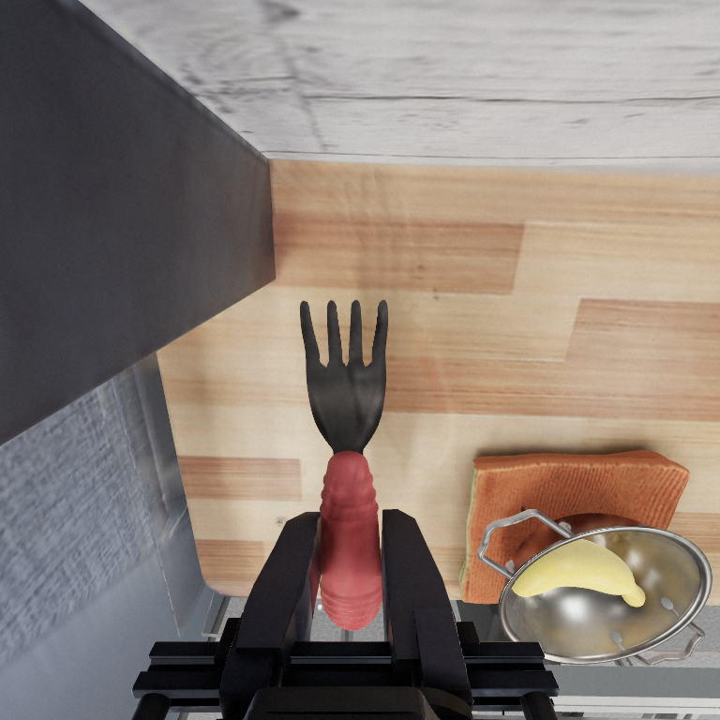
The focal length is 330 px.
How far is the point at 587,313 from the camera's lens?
0.487ft

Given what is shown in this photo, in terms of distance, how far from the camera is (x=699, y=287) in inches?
5.67

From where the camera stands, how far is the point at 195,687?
77 millimetres

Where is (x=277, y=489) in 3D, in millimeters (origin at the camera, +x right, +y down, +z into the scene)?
(-46, 73, 184)

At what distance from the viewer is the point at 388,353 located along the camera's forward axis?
6.12 inches

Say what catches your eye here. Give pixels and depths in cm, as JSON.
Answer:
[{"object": "red handled fork", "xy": [351, 549], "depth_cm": 11.1}, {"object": "silver metal wok", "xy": [672, 597], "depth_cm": 16.7}]

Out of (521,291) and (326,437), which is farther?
(521,291)

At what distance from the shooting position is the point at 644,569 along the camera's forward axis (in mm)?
177

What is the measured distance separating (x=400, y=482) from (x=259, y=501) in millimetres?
81

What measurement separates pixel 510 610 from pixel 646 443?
114mm

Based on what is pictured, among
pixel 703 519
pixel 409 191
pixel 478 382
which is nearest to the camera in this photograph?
pixel 409 191

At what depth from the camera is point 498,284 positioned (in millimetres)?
144

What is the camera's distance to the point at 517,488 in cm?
17.1

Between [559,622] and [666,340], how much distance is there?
0.164 meters

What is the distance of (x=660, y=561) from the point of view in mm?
170

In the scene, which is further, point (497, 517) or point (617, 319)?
point (497, 517)

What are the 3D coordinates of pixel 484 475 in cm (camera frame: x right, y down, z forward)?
(6.2, 5.8, 16.5)

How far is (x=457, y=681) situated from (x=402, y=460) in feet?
0.349
